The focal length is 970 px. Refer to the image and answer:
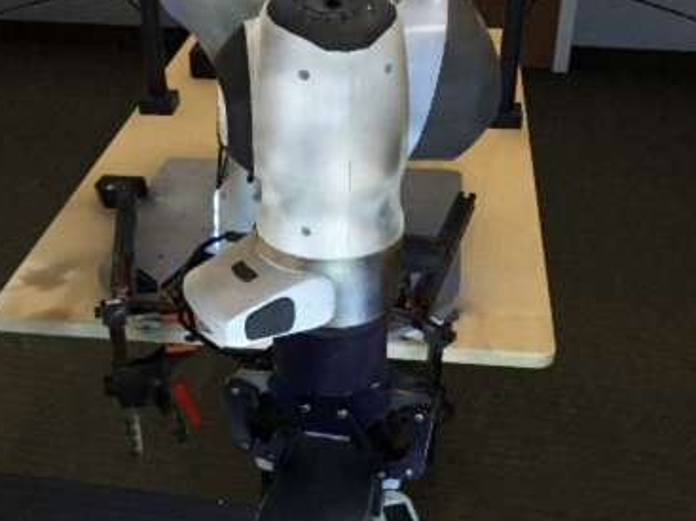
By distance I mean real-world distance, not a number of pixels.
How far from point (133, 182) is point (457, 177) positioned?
1.578ft

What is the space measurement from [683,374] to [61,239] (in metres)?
1.587

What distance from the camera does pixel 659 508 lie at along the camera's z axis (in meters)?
1.936

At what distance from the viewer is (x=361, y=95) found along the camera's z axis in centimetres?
51.0

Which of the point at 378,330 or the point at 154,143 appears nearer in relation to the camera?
the point at 378,330

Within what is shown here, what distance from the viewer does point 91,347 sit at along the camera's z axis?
241.1cm

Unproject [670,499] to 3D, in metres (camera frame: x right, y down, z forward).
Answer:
(0.648, 0.482, 1.961)

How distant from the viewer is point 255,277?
560 millimetres

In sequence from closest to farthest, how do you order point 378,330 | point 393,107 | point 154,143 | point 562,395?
point 393,107
point 378,330
point 154,143
point 562,395

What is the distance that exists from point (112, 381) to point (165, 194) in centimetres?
36.4

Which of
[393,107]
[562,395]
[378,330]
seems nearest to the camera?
[393,107]

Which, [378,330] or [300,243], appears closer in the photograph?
[300,243]

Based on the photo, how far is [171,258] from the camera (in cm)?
127.3

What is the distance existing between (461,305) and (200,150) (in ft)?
1.958

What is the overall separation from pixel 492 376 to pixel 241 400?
1736 millimetres

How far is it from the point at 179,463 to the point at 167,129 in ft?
2.456

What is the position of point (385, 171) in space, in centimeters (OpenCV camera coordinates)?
(2.0, -4.8, 53.7)

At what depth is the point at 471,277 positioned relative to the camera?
4.126ft

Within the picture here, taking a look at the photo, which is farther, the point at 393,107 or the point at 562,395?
the point at 562,395

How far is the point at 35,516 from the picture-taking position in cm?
88.4

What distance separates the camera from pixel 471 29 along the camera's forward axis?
61.6cm

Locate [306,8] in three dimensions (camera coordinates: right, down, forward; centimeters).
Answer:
(-2.3, -13.2, 53.0)

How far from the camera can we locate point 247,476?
1998 millimetres
